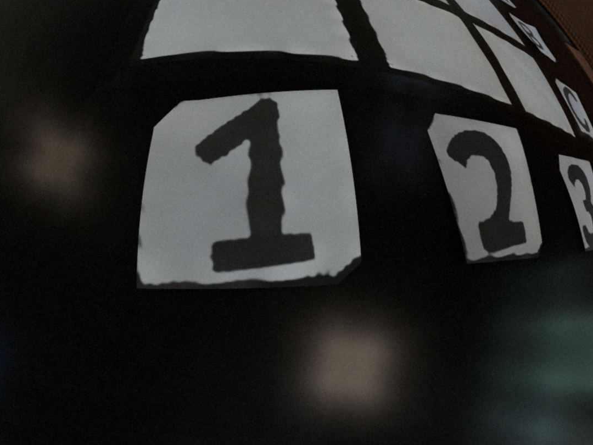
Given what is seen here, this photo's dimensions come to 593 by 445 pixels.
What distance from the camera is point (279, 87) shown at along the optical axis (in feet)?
0.301

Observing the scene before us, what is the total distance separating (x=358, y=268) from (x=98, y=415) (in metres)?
0.085

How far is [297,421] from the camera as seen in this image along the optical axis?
0.063 m

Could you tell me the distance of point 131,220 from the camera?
2.75 inches

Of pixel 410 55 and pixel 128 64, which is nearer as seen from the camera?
pixel 128 64

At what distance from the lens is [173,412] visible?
0.189ft

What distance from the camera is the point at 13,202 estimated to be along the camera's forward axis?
0.204ft

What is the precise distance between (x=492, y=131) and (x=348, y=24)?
8.2 cm

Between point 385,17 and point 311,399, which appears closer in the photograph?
point 311,399

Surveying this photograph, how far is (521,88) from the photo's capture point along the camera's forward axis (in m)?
0.135

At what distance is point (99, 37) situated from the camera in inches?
3.43

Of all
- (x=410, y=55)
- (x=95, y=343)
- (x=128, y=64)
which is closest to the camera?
(x=95, y=343)

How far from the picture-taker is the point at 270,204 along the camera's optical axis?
0.248 ft

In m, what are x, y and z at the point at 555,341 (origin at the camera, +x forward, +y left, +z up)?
(0.087, -0.122, -0.053)

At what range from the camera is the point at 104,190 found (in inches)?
2.77

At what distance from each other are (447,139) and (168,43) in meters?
0.116

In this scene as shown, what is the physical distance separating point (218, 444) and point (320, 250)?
2.35 inches

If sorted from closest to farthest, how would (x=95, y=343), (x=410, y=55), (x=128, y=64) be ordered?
(x=95, y=343)
(x=128, y=64)
(x=410, y=55)

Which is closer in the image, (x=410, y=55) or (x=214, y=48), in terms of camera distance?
(x=214, y=48)

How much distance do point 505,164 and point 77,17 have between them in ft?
0.718

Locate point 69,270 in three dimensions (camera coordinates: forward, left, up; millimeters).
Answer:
(62, 64, -13)

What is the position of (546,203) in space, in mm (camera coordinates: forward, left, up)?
(108, -128, 11)

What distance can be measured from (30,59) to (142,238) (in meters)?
0.122
